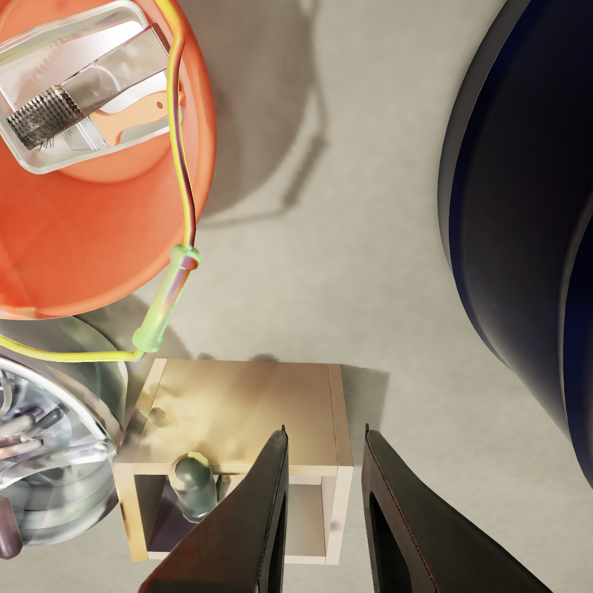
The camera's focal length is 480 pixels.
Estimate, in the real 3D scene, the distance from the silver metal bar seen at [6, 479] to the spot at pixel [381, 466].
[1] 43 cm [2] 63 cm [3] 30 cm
[2] 63 cm
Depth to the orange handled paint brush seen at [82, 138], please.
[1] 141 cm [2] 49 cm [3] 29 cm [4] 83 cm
[2] 49 cm
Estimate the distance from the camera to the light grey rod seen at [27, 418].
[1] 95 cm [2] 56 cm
[2] 56 cm
